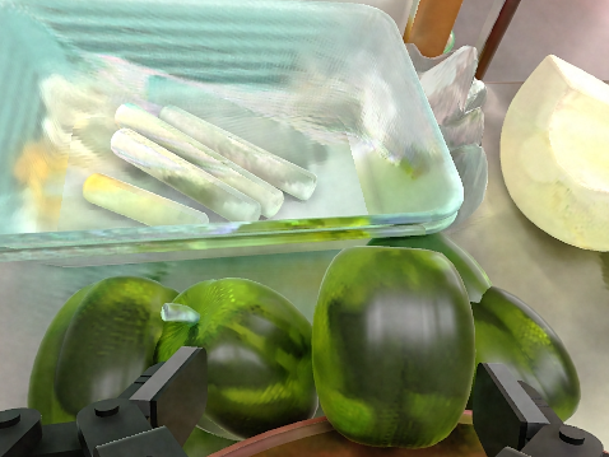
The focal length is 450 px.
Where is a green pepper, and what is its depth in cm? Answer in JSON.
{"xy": [401, 312], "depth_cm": 20.7}
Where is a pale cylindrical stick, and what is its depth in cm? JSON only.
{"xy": [124, 140], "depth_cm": 35.7}
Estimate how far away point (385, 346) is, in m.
0.202
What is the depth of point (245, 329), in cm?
22.7
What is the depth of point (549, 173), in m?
0.401
